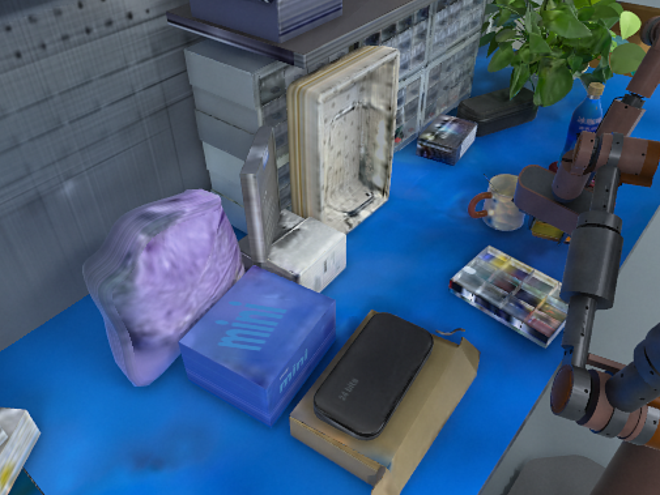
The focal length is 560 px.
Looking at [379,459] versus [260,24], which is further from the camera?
[260,24]

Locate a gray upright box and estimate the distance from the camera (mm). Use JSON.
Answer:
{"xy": [260, 175], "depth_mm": 889}

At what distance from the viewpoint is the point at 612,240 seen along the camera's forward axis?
70.5 centimetres

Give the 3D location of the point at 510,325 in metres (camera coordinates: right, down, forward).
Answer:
(0.308, 0.134, 0.986)

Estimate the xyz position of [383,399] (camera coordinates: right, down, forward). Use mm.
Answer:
(73, 211, 795)

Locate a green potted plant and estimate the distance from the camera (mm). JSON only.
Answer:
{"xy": [543, 71], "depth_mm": 1409}

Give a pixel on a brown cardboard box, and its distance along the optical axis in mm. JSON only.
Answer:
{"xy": [437, 396], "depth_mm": 825}

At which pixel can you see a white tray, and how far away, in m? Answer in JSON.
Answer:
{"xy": [348, 137], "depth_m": 1.169}

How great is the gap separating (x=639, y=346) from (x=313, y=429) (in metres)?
0.423

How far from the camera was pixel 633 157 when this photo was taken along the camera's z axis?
74.3cm

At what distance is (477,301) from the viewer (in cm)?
101.2

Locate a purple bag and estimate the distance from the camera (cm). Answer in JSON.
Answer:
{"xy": [144, 308], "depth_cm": 81.2}

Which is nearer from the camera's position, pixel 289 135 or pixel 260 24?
pixel 260 24

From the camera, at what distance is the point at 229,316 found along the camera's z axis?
0.875 meters

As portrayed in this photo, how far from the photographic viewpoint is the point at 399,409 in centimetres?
79.9

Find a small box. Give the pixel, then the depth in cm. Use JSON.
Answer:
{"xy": [437, 137], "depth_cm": 136.6}

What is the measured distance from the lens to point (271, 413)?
0.822 m

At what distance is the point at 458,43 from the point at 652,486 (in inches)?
41.32

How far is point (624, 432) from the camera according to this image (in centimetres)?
65.2

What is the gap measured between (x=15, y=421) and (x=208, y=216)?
1.312 ft

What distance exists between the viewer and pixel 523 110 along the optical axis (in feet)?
4.816

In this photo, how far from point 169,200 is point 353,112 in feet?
1.513

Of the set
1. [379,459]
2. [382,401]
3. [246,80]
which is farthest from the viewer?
[246,80]
